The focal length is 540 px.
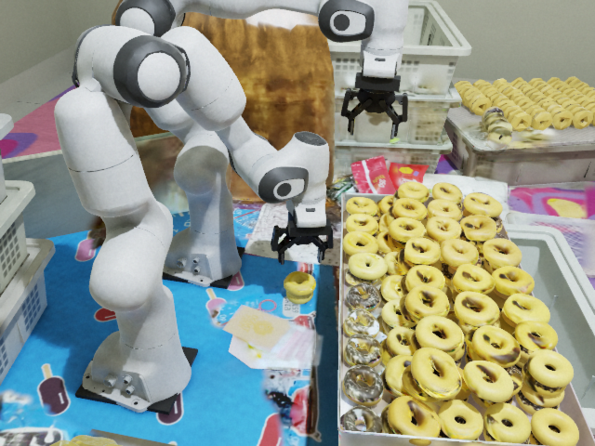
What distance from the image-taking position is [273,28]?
1.521 meters

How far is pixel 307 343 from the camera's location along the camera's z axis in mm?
1258

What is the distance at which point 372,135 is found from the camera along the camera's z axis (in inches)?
69.55

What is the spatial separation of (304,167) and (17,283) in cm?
65.8

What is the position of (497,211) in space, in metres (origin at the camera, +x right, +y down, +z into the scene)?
(0.452, -0.026, 1.228)

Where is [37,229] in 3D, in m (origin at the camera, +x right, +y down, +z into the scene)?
(-0.728, 0.020, 1.526)

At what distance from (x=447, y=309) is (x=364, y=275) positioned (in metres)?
0.205

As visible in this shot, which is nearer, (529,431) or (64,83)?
(529,431)

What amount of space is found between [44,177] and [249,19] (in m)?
0.688

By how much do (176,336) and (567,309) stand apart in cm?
86.7

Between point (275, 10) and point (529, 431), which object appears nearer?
point (529, 431)

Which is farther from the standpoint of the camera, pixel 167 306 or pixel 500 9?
pixel 500 9

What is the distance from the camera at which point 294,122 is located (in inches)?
65.24

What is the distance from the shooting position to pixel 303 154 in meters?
1.107

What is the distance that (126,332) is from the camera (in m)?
1.023

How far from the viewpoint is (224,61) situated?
3.020 ft

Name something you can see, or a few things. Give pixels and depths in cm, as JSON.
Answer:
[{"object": "yellow donut", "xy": [378, 262], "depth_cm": 115.3}, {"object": "donuts", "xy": [538, 106], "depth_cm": 186.5}]

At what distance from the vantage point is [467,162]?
1893mm
